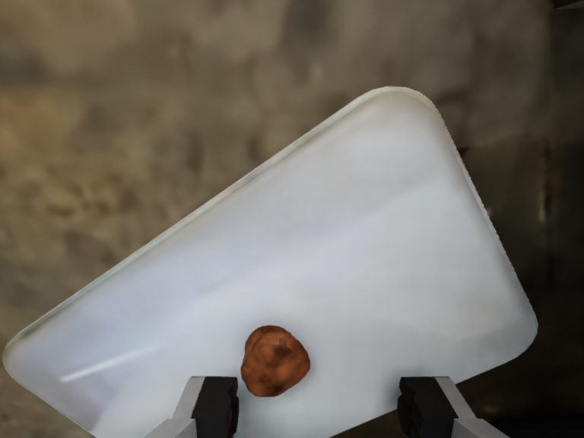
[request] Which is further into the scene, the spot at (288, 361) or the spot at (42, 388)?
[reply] spot at (42, 388)
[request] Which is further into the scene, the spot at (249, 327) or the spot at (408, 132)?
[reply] spot at (249, 327)
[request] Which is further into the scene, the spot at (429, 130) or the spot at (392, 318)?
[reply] spot at (392, 318)
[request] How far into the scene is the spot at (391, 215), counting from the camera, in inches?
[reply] 4.1
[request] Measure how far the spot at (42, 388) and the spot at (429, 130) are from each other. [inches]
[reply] 7.3
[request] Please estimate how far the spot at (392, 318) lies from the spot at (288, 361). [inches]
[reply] 1.7
